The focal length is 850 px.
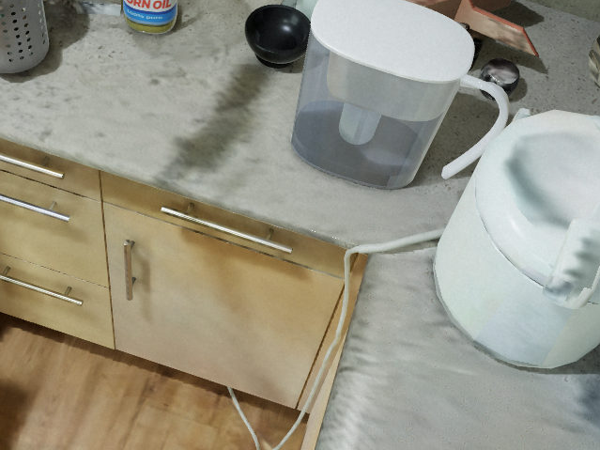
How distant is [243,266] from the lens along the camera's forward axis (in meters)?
1.404

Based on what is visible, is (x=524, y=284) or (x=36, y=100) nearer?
(x=524, y=284)

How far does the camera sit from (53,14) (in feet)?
4.427

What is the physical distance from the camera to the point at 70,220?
4.710 feet

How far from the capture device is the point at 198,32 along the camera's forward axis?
4.507 feet

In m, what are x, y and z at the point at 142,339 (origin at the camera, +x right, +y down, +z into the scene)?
(-0.328, 0.238, 1.762)

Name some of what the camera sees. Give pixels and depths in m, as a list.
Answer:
- water filter pitcher (342, 116): 1.141 m
- drawer (52, 310): 1.765 m
- black bowl (285, 33): 1.367 m
- cabinet door (235, 326): 1.591 m
- water jug lid (389, 50): 1.057 m

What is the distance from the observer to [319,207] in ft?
4.016

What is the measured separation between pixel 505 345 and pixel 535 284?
0.481 feet

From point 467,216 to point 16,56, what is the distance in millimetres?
697

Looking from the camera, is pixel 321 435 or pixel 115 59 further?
pixel 115 59

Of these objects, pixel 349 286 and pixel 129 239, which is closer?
pixel 349 286

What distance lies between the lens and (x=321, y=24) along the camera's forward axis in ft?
3.496

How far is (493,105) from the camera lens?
54.35 inches

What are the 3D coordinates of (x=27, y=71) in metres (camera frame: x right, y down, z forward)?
(-0.412, -0.232, 1.279)

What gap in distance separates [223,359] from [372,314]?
2.146ft

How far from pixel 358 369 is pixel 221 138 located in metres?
0.406

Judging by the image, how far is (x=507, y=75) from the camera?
1350 mm
